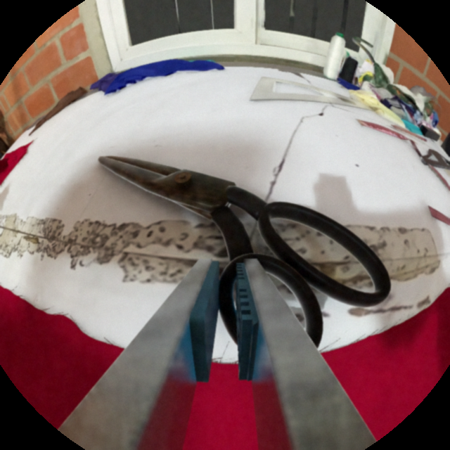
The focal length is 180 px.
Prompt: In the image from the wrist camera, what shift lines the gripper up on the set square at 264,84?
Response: 6.5 cm right; 27.5 cm up

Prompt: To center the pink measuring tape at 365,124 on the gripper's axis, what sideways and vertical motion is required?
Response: 22.4 cm right; 18.3 cm up

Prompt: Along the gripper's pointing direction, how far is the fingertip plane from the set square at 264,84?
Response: 20.3 cm

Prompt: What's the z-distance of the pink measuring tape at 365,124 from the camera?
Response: 20.2 cm

